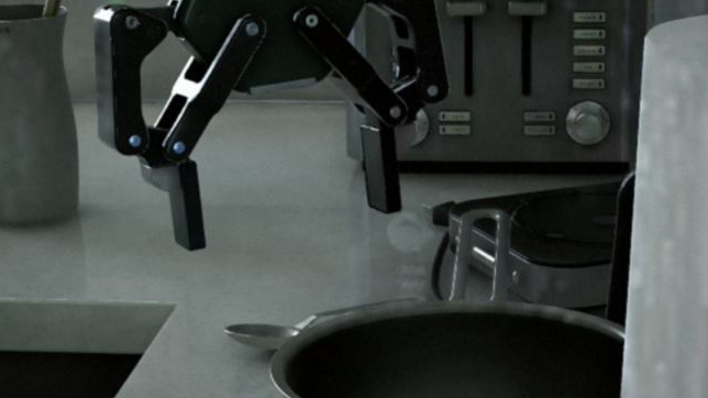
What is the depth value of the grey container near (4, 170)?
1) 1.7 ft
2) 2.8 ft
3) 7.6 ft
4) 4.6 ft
4)
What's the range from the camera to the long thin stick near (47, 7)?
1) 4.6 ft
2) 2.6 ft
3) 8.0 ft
1)
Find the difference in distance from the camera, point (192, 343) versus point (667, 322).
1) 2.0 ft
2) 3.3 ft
1)
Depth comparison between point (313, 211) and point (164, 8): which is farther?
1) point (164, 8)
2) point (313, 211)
2)
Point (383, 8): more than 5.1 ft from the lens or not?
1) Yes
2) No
2)
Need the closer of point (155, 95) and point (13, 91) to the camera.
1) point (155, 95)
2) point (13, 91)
2)
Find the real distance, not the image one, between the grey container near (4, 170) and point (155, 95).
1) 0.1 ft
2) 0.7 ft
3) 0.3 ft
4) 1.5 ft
4)
